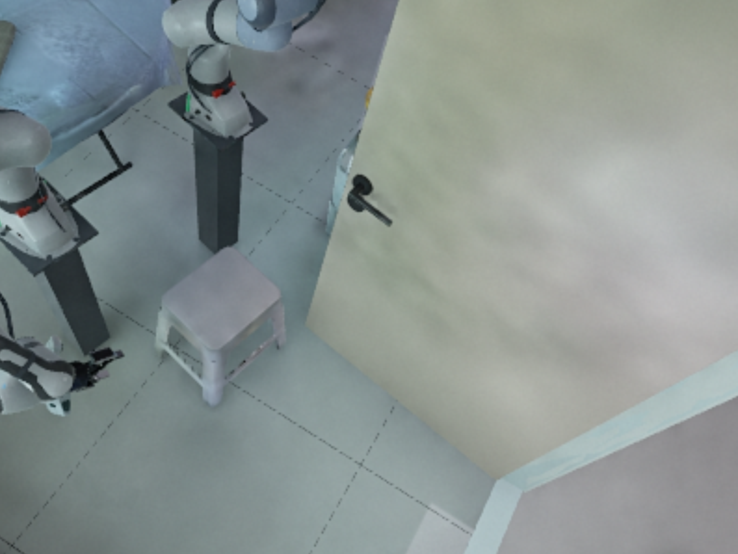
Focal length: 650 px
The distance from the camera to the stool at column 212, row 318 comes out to 2.0 meters.
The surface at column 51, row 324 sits 2.3 meters from the camera.
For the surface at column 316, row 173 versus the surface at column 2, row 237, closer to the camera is the surface at column 2, row 237.
